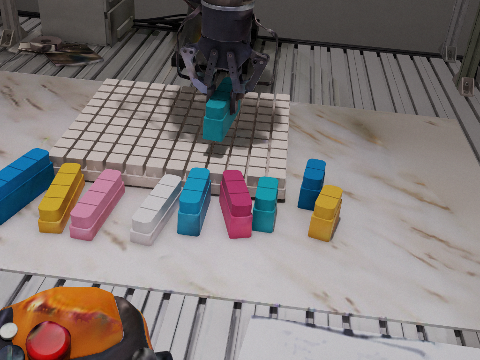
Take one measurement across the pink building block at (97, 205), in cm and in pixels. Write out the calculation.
Physical span ≈ 5.0 cm
Opposite edges: (82, 195), (109, 214)
Apparent span = √((109 - 82)² + (214 - 195)²) = 33 px
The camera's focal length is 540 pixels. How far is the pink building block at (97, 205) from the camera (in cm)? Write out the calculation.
Distance = focal length · physical span / apparent span = 540 · 5.0 / 33 = 81.8 cm
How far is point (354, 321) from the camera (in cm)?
66.2
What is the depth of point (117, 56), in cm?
134.7
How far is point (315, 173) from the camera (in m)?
0.828
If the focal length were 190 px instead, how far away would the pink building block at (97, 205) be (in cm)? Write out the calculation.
Distance = focal length · physical span / apparent span = 190 · 5.0 / 33 = 28.8 cm
